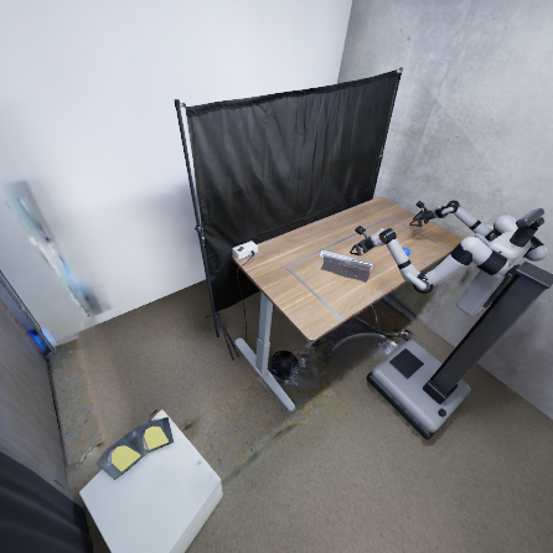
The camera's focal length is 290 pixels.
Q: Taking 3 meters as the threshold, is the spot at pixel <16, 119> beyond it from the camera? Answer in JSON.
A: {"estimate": false}
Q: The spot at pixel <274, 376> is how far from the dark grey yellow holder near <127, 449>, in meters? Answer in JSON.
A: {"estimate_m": 1.01}
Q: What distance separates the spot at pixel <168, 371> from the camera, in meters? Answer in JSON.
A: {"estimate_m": 2.13}
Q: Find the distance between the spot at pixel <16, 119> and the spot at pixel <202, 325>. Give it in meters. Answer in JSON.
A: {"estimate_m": 1.74}
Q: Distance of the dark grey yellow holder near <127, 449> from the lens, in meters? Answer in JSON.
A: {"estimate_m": 1.48}
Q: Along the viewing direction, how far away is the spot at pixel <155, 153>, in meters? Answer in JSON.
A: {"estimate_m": 1.83}
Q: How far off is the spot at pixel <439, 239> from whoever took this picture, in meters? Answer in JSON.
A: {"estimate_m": 2.07}
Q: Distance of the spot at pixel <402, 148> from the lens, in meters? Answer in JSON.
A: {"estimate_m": 2.19}
